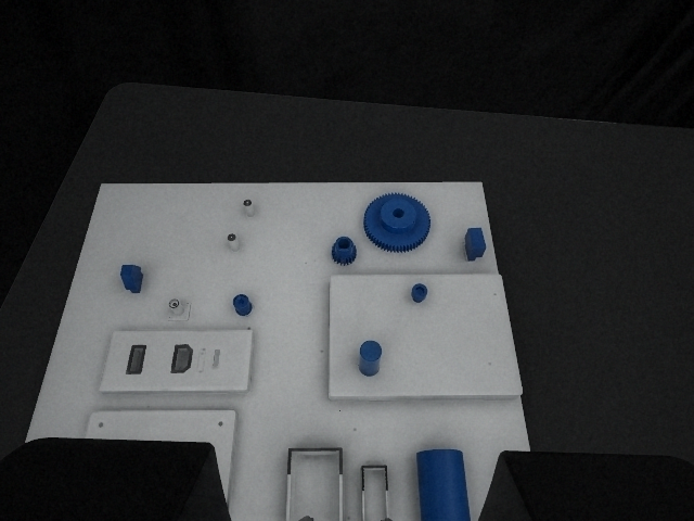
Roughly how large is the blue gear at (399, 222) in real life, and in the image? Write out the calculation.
Physical size ≈ 6.3 cm
Edges: (363, 222), (430, 222)
Size in pixels = 430 - 363 = 67 px
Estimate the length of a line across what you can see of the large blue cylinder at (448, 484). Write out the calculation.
Physical size ≈ 3.2 cm
Edges: (418, 487), (466, 483)
Size in pixels = sqrt((466 - 418)^2 + (487 - 483)^2) = 48 px
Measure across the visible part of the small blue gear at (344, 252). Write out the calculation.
Physical size ≈ 2.7 cm
Edges: (344, 236), (344, 265)
Size in pixels = 265 - 236 = 29 px
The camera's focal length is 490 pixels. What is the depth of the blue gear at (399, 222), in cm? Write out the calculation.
Depth = focal length * physical size / size in pixels = 490 * 6.3 / 67 = 46.1 cm
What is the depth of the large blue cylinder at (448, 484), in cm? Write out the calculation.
Depth = focal length * physical size / size in pixels = 490 * 3.2 / 48 = 32.7 cm
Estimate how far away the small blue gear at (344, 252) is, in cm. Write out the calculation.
Depth = focal length * physical size / size in pixels = 490 * 2.7 / 29 = 45.6 cm
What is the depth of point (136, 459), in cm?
4.6
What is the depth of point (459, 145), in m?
0.53
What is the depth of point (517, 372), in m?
0.39
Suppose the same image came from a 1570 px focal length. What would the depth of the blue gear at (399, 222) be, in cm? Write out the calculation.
Depth = focal length * physical size / size in pixels = 1570 * 6.3 / 67 = 147.6 cm
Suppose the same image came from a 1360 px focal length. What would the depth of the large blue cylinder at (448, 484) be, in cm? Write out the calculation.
Depth = focal length * physical size / size in pixels = 1360 * 3.2 / 48 = 90.7 cm
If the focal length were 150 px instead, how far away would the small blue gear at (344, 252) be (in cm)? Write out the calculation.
Depth = focal length * physical size / size in pixels = 150 * 2.7 / 29 = 14.0 cm
